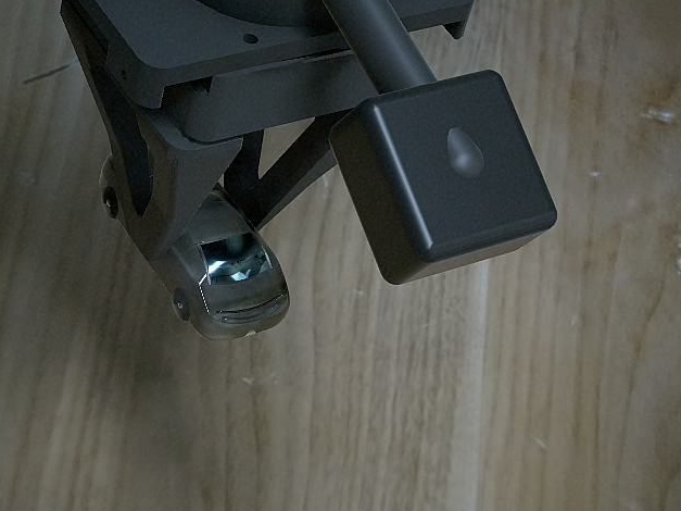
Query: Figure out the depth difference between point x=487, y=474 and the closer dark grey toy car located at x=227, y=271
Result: It's 0.097 m farther away.
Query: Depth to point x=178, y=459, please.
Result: Estimated at 0.682 m.
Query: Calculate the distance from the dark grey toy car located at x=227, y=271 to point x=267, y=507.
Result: Close to 0.098 m.
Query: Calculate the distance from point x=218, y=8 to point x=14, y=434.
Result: It's about 0.187 m.
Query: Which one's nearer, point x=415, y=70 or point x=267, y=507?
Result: Going with point x=415, y=70.
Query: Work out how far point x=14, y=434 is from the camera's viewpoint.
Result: About 0.673 m.
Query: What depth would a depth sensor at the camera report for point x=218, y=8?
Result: Estimated at 0.545 m.
